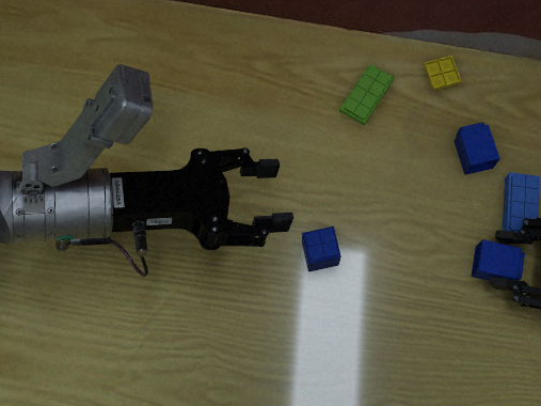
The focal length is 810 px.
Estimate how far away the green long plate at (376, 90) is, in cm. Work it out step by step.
Real size ≈ 6.3 cm
Edges: (351, 118), (382, 70)
Size in pixels = sqrt((382 - 351)^2 + (118 - 70)^2) = 57 px
Distance from the camera = focal length * real size / size in pixels = 810 * 6.3 / 57 = 89.5 cm
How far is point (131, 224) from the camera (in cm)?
65.9
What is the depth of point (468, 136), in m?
0.826
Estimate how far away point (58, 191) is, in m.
0.628
